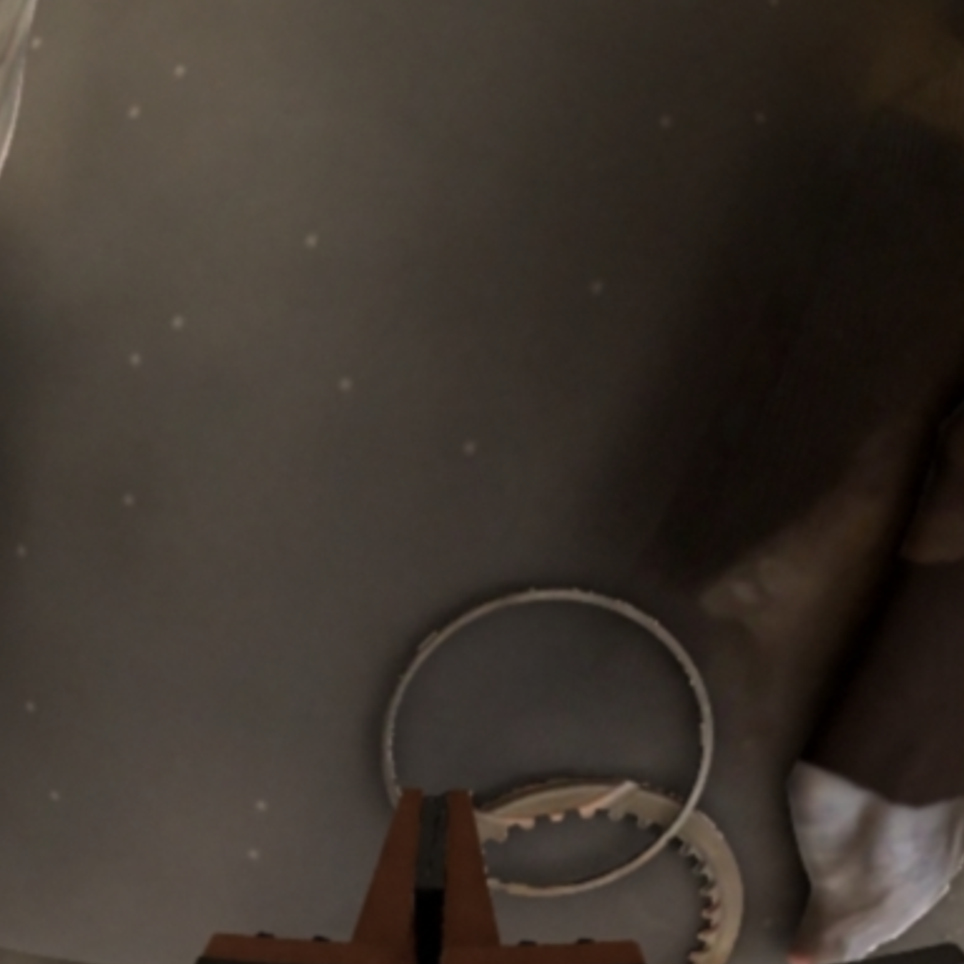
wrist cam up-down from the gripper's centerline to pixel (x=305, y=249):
up 0.132 m
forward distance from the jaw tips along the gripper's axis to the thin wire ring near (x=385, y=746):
0.074 m
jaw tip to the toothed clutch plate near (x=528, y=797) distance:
0.083 m
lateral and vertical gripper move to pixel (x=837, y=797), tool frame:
right 0.119 m, then down 0.027 m
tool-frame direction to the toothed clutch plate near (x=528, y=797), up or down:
down
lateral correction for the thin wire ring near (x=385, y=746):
left 0.017 m
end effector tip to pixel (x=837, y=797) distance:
0.138 m
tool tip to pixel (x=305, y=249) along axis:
0.078 m
